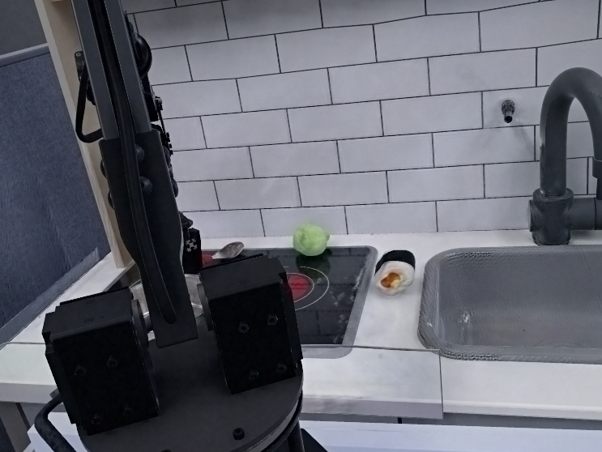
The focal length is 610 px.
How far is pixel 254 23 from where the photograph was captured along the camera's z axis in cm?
61.8

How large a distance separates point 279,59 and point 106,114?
0.400 metres

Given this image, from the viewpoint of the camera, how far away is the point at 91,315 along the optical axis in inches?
9.39

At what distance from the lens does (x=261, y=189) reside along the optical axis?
694mm

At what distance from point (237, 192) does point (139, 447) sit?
1.595ft

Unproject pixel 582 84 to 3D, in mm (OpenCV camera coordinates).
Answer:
(221, -111, 483)

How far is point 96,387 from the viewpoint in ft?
0.778

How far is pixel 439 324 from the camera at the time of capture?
0.598 metres

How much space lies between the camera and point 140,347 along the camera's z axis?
0.785 ft

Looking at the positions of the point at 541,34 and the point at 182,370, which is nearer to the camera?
the point at 182,370

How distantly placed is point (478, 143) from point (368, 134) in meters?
0.111

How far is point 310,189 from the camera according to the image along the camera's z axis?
0.680 m

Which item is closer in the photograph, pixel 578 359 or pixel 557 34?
pixel 578 359

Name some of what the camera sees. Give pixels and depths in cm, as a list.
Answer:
- toy sushi roll (391, 270): 53.8 cm
- tap lever (600, 204): 57.4 cm

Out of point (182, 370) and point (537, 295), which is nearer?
point (182, 370)

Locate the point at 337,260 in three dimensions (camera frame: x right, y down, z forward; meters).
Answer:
(0.037, 0.036, 0.627)

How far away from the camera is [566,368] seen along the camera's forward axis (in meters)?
0.430

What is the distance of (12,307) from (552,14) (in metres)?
0.696
